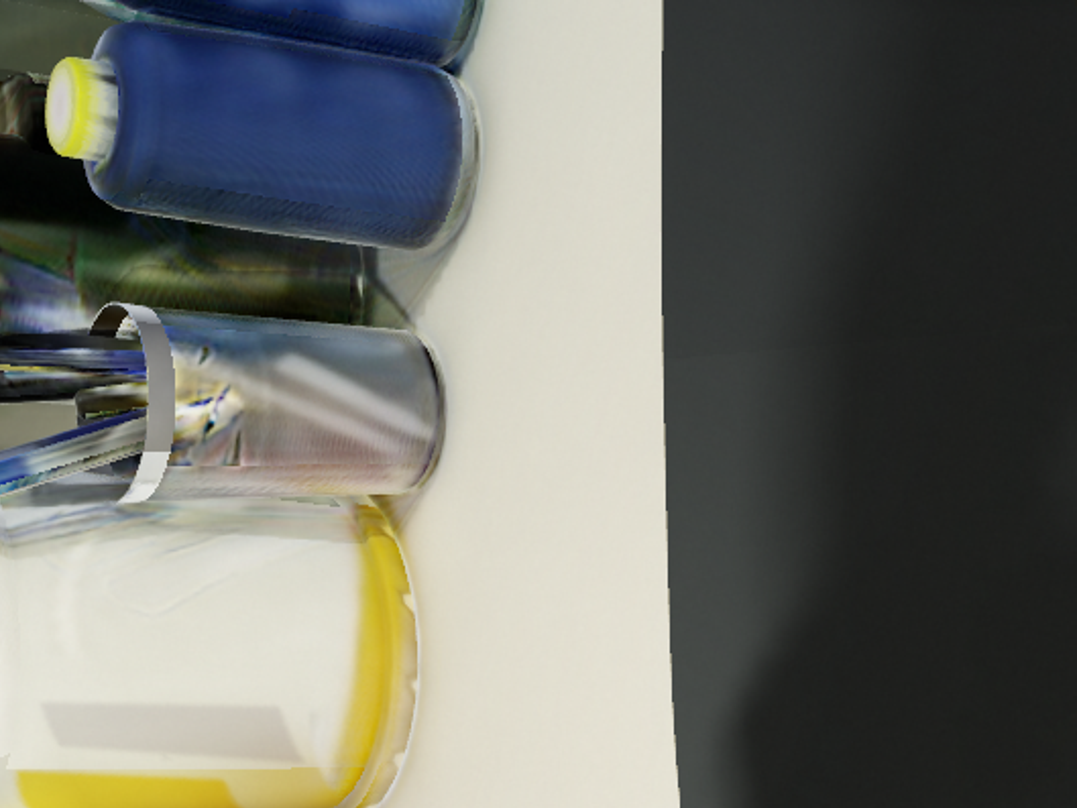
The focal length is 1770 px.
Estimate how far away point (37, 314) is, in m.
0.507
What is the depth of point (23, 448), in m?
0.483
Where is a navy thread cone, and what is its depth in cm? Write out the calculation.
Position in the image: (157, 139)
Endpoints: (46, 103), (474, 164)
Apparent size = sqrt((474 - 46)**2 + (164 - 103)**2) = 432 px
Actual size ~ 11.6 cm
Depth = focal length * actual size / apparent size = 1770 * 11.6 / 432 = 47.5 cm
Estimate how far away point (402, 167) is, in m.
0.491
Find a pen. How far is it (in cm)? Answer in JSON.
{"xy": [98, 452], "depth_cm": 47.7}
